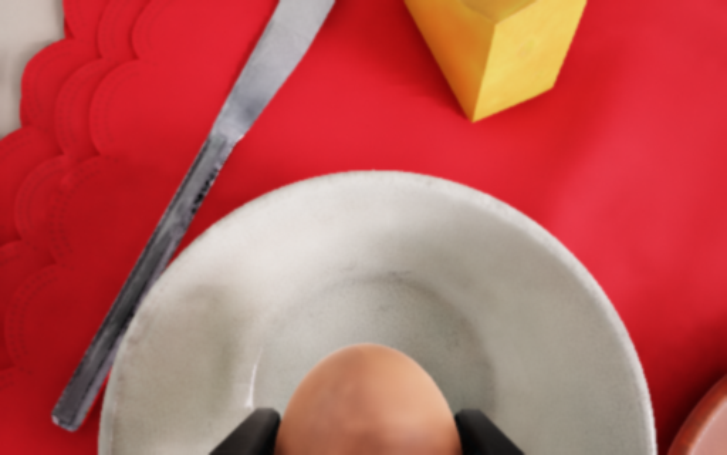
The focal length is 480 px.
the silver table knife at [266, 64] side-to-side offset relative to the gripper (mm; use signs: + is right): -35
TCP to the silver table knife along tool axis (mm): 71
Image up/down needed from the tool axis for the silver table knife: up
